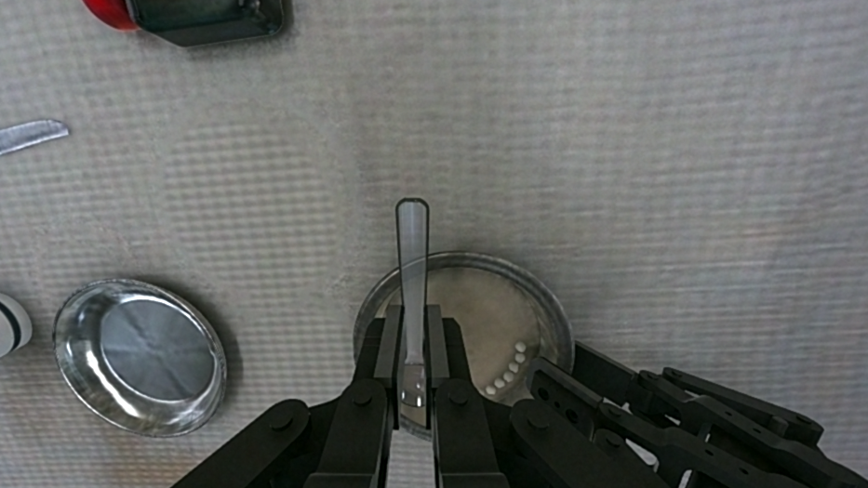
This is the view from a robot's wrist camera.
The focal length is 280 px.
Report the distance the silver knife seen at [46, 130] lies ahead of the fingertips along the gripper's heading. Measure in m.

roughly 0.122 metres

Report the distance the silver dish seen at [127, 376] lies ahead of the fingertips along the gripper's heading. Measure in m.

roughly 0.090 metres

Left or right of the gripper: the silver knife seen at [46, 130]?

left

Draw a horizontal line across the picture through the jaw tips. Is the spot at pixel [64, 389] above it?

no

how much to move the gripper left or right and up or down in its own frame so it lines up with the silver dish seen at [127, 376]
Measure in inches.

9.7 inches left, 4.9 inches down

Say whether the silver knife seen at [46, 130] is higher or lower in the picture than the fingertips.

higher

